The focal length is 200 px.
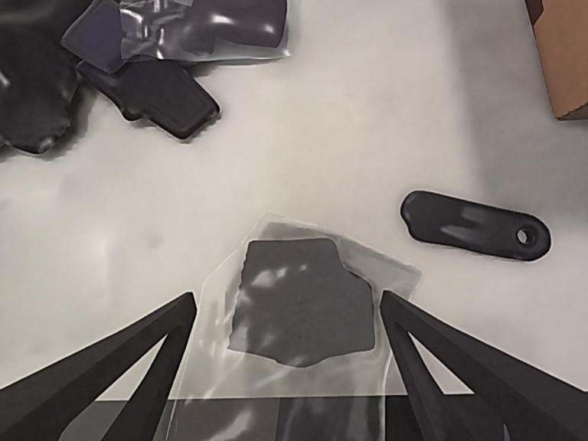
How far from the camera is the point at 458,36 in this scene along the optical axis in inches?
6.58

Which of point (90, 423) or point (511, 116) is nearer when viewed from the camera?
point (511, 116)

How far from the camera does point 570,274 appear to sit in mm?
134

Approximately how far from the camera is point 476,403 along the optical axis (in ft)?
1.815

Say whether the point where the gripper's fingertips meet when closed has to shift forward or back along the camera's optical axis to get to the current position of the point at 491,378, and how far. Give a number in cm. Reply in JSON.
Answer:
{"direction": "back", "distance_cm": 5.6}

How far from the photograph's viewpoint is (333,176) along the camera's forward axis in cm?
14.6

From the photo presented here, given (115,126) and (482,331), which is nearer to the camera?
(482,331)

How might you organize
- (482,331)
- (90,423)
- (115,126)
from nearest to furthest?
(482,331) < (115,126) < (90,423)

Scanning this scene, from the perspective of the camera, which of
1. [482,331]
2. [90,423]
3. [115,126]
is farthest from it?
[90,423]

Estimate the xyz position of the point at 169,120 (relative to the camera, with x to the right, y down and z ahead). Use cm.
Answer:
(-8.9, -7.1, 14.4)

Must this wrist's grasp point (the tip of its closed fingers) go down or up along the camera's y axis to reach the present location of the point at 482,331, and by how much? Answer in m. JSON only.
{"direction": "down", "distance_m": 0.028}

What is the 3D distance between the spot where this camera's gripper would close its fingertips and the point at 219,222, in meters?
0.072

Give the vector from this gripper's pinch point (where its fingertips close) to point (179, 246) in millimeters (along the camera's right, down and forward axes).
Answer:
(-75, -25, 30)

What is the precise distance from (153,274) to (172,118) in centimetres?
10.9

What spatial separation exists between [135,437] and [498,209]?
0.220 m

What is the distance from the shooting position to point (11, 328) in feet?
0.420

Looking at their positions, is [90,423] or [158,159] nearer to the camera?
[158,159]

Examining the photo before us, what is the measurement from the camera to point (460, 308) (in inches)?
5.13

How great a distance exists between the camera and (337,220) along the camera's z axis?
140 millimetres

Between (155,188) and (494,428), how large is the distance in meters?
0.948

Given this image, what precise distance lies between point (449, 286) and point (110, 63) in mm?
271

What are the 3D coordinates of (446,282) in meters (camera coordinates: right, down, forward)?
(0.100, 0.040, 0.133)

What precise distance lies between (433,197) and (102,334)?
233 millimetres

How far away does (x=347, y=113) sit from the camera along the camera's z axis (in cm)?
15.5

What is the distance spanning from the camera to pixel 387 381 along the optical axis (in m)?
0.123

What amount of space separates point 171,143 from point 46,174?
9.1cm

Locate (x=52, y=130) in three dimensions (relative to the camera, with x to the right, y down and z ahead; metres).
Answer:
(-0.166, -0.062, 0.139)
